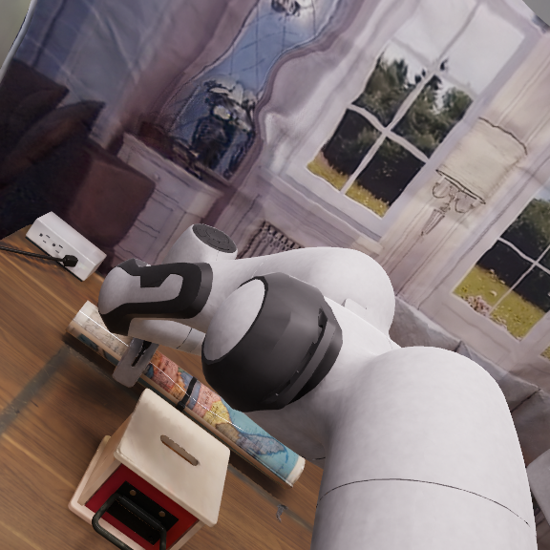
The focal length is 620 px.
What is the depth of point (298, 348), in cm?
38.8
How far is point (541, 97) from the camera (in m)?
1.022
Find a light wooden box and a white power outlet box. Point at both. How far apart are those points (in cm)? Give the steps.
Light wooden box: pixel (143, 438), depth ≈ 76.8 cm
White power outlet box: pixel (63, 239), depth ≈ 116.9 cm
Offset across the image ≈ 33.3 cm
Depth offset = 116.9 − 76.8 = 40.1 cm
Straight-line distance = √(offset across the image² + depth offset²) = √(33.3² + 40.1²) = 52.1 cm
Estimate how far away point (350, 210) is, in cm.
113.0
